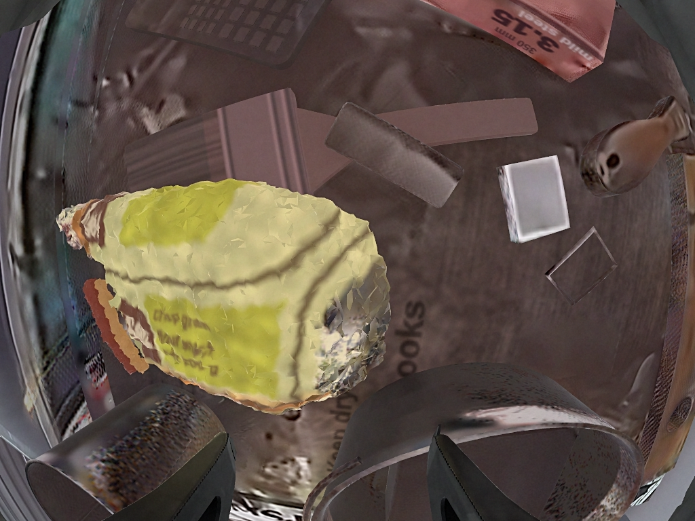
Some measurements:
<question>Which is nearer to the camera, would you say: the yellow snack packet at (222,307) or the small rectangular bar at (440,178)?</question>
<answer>The yellow snack packet</answer>
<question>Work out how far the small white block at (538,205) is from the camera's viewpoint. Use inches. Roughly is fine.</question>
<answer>6 in</answer>
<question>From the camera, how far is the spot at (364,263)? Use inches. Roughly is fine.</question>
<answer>6 in</answer>
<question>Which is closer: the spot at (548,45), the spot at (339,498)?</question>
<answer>The spot at (548,45)</answer>
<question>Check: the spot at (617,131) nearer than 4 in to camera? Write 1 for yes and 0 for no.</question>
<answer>0</answer>
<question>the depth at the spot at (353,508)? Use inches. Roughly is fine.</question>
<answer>7 in</answer>
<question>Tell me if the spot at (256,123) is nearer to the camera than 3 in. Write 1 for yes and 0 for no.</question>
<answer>0</answer>
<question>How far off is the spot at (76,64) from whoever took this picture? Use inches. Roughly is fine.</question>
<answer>6 in</answer>
